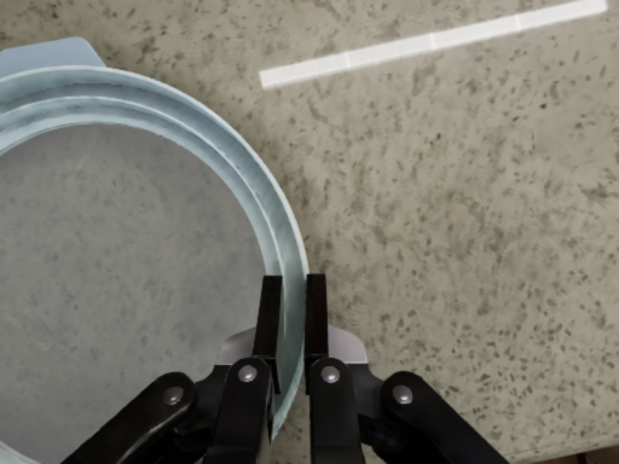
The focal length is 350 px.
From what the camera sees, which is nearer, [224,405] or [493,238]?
[224,405]

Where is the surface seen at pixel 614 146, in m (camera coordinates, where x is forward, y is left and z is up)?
(0.165, -0.143, 0.040)

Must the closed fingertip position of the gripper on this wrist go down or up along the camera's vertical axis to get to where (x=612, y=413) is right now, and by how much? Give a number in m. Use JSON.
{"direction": "down", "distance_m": 0.062}

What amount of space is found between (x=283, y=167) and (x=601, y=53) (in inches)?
6.23

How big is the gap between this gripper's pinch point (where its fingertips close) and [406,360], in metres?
0.069

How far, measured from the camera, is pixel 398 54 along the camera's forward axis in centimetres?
16.6

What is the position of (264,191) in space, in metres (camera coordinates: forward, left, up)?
(0.145, 0.019, 0.017)

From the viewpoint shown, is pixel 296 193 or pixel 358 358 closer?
pixel 358 358

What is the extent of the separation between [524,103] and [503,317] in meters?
0.101

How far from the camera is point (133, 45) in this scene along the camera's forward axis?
16.7cm

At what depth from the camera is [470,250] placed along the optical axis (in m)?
0.166

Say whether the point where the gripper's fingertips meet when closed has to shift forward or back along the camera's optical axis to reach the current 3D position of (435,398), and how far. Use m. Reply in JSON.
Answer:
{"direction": "back", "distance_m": 0.049}

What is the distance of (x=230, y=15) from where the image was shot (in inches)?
6.54

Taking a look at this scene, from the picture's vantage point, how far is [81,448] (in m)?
0.081

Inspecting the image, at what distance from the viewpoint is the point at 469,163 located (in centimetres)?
16.6

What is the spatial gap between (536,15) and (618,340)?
0.517 feet

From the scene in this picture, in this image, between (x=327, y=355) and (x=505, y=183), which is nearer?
(x=327, y=355)

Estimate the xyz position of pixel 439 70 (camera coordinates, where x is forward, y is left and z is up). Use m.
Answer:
(0.166, -0.061, 0.076)

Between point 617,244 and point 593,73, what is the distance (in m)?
0.081

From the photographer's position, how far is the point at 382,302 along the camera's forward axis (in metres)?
0.167

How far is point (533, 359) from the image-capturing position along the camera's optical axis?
16.6 centimetres

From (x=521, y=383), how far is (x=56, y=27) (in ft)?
0.910

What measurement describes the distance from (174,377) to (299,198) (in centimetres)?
9.5

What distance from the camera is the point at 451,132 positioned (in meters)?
0.166

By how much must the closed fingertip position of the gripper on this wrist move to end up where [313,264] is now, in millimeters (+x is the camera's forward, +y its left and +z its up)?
(27, -7, 9)
